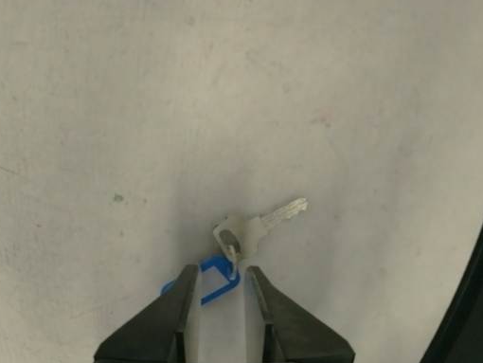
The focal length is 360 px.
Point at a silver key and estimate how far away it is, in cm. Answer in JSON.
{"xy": [259, 228], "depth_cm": 18.1}
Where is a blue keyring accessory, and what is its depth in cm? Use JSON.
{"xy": [213, 268], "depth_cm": 18.8}
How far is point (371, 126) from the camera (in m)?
0.17
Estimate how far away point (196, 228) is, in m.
0.18
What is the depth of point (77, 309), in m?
0.20
